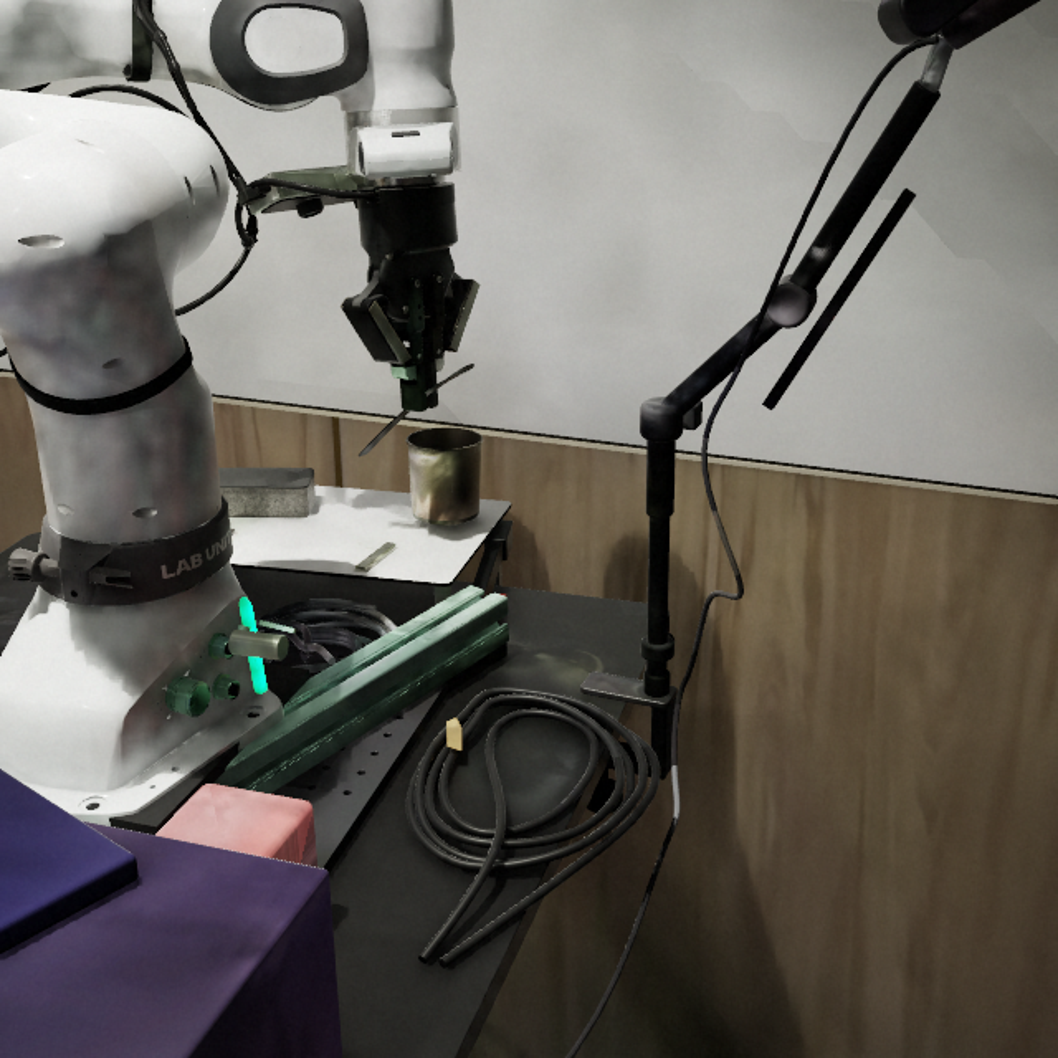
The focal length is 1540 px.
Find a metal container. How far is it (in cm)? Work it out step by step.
Pixel: (437, 483)
Endpoints: (409, 476), (481, 476)
Size in pixels = 481 - 409 = 72 px
True size: about 6.1 cm
Distance from the camera = focal length * true size / size in pixels = 1540 * 6.1 / 72 = 130.5 cm
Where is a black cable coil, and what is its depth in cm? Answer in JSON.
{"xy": [453, 738], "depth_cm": 107.2}
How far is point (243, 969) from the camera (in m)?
0.686
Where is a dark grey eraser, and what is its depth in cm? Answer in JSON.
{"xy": [265, 501], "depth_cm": 133.1}
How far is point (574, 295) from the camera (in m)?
1.572
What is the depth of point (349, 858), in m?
0.967
